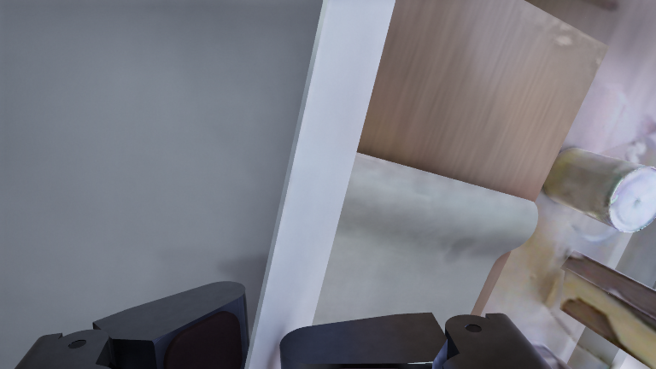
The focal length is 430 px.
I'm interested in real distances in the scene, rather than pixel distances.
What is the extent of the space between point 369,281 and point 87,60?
0.377 m

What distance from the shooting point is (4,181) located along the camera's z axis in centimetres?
25.7

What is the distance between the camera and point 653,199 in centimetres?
104.7

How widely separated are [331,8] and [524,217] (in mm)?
475

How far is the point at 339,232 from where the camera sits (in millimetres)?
476

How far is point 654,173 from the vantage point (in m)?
1.025

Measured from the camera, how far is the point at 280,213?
0.088 metres

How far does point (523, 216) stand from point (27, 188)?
0.469 metres

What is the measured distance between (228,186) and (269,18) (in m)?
0.088

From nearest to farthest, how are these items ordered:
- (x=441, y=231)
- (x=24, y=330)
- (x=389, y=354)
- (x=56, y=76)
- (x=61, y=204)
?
(x=389, y=354) < (x=56, y=76) < (x=61, y=204) < (x=24, y=330) < (x=441, y=231)

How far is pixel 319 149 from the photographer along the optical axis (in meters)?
0.111

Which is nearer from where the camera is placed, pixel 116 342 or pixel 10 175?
pixel 116 342

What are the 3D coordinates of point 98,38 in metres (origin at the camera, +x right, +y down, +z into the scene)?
(-0.120, -0.076, 0.223)

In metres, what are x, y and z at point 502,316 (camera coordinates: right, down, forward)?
(0.058, 0.044, 0.142)

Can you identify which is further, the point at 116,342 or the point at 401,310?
the point at 401,310

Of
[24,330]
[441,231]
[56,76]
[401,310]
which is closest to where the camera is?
[56,76]

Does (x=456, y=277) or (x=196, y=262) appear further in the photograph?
(x=456, y=277)

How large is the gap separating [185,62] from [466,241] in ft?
1.291

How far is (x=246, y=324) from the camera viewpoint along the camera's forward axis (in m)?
0.170

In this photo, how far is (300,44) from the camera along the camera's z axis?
0.205m

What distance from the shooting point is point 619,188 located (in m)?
1.012

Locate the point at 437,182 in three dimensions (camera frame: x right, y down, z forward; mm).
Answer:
(117, -2, 457)

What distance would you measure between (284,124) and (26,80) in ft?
0.492
